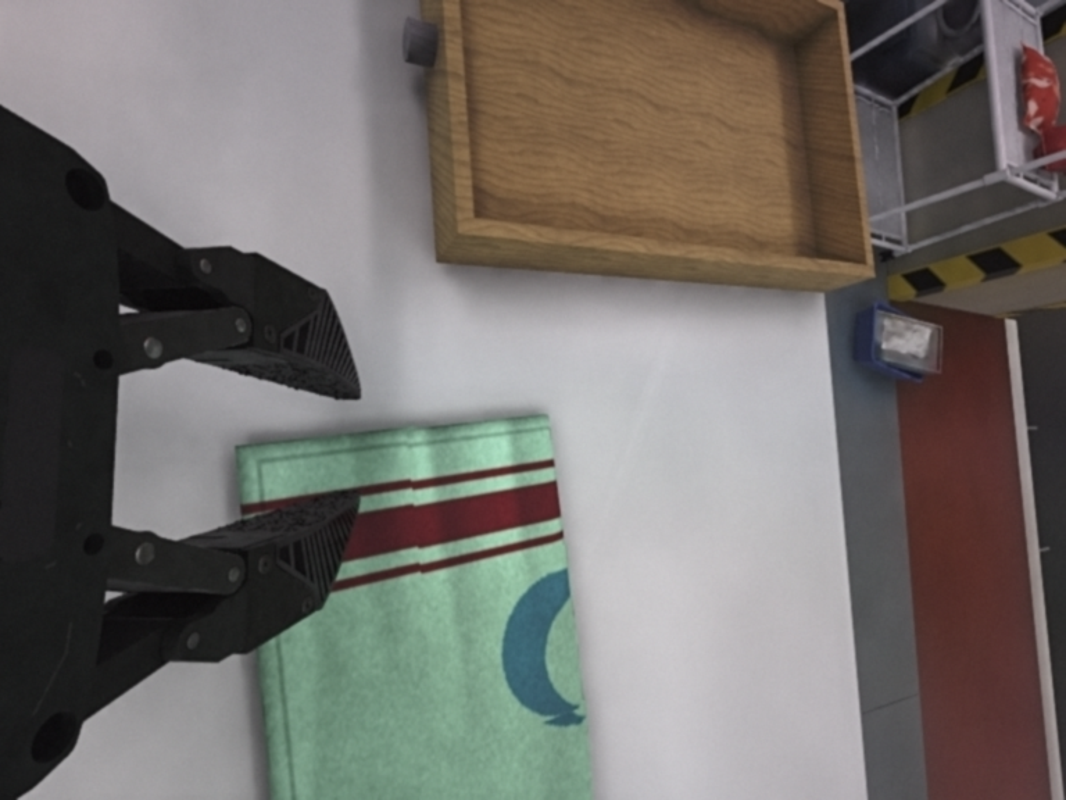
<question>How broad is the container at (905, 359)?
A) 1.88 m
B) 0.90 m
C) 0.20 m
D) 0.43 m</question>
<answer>C)</answer>
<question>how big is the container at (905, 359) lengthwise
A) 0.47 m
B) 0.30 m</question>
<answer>B)</answer>
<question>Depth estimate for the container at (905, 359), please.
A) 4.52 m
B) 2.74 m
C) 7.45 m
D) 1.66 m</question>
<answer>D)</answer>
